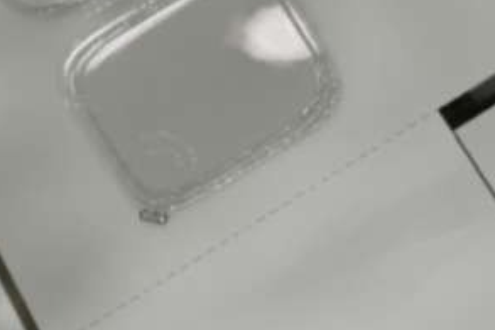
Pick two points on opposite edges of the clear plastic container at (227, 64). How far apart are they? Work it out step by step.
Real span ≈ 17.9 cm
Opposite edges: (94, 148), (302, 17)
Apparent span = √((302 - 94)² + (148 - 17)²) = 246 px
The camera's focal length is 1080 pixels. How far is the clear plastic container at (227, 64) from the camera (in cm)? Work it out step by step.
Depth = focal length × real span / apparent span = 1080 × 17.9 / 246 = 78.6 cm
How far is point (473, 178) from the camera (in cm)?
77.1
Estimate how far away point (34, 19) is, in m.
0.831
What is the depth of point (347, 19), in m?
0.804
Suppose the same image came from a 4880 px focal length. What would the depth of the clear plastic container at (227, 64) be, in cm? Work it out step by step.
Depth = focal length × real span / apparent span = 4880 × 17.9 / 246 = 355.1 cm
